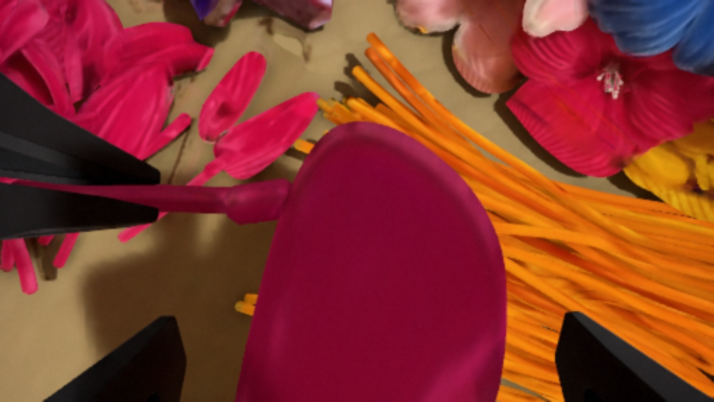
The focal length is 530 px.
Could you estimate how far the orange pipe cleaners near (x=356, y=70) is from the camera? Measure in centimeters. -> About 28.9 cm from the camera.
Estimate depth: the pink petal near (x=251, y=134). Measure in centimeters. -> Roughly 32.4 cm from the viewpoint.
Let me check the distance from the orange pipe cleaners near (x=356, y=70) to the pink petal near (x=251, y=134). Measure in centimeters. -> About 7.9 cm.
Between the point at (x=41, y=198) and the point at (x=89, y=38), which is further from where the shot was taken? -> The point at (x=89, y=38), I'd say.
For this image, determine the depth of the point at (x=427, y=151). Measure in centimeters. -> 13.3 cm, roughly.
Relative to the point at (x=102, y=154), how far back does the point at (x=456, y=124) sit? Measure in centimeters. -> Around 17.0 cm, I think.
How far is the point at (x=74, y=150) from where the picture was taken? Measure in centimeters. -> It's 10.9 cm away.
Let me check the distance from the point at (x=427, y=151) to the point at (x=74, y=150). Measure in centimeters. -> About 8.0 cm.
